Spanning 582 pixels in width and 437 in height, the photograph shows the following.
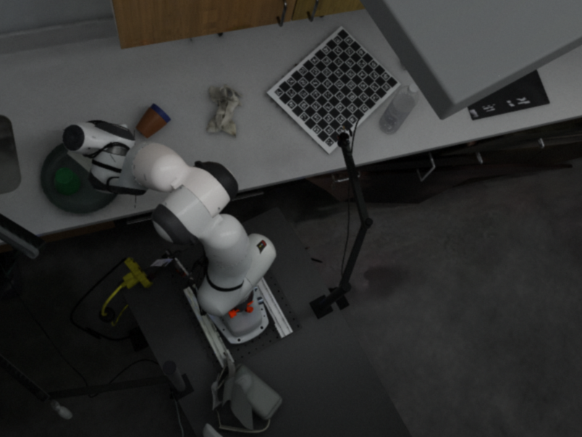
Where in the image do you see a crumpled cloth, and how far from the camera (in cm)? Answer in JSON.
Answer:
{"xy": [225, 124], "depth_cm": 227.2}

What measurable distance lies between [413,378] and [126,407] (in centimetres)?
121.4

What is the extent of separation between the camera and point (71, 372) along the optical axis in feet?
9.327

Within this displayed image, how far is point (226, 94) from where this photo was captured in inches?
89.39

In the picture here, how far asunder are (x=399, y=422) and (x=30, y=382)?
3.643ft

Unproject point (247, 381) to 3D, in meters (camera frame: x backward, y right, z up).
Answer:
(-2.090, -0.128, -0.486)

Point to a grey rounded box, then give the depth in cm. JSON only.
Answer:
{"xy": [252, 388], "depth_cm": 208.4}

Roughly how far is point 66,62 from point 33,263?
40.13 inches

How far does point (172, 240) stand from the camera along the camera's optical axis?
5.158ft

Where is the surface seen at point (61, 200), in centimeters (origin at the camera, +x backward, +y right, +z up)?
(-214.7, -70.5, 5.6)

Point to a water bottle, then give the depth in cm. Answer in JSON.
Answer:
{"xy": [407, 105], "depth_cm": 214.7}

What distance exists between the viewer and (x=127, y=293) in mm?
2186

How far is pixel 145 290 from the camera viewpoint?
7.206 ft

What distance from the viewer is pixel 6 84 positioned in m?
2.232

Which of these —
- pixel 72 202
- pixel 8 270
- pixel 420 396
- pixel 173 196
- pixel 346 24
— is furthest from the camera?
pixel 420 396

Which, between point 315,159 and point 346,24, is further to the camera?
point 346,24

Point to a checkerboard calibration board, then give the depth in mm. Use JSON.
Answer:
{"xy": [315, 88], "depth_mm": 2361}

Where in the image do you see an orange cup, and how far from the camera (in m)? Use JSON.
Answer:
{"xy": [153, 124], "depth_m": 2.199}

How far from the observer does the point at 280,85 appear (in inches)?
92.09

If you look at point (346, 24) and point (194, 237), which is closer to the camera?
point (194, 237)

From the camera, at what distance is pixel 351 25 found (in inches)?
97.31

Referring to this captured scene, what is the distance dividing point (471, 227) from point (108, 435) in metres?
1.833
